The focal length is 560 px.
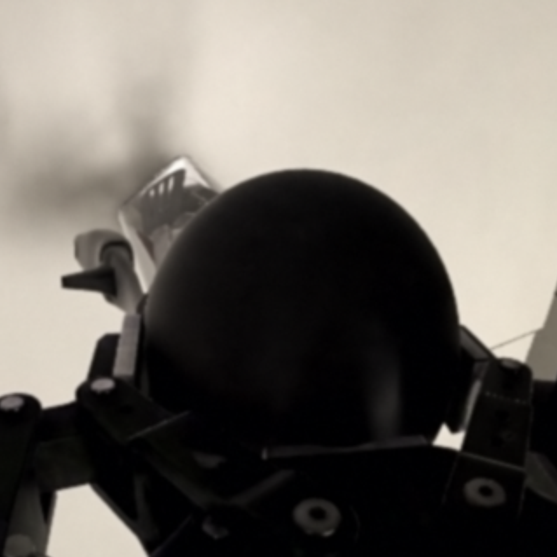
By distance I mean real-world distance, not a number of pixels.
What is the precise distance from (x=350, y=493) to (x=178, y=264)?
0.068 meters

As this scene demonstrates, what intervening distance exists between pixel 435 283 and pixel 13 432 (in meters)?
0.094

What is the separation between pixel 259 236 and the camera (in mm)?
119

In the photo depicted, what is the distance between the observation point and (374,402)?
111 millimetres

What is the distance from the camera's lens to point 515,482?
0.076 m

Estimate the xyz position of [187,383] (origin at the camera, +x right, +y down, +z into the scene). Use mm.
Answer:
(-20, 23, 119)

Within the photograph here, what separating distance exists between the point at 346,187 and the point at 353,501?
7.1cm

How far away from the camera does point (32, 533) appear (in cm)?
8.4

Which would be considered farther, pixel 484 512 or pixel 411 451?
pixel 411 451

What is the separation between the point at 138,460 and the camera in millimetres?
93

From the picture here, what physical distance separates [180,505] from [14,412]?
3.7cm

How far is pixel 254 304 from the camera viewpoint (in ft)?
0.368

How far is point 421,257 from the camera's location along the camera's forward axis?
0.404 ft

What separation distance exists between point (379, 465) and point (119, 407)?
50 mm

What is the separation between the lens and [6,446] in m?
0.087

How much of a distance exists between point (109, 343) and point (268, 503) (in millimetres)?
83

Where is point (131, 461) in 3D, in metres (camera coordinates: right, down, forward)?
(-0.025, 0.033, 0.093)

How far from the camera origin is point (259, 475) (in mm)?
80

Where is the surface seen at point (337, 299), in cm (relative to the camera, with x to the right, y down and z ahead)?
(1.2, 0.4, 11.0)
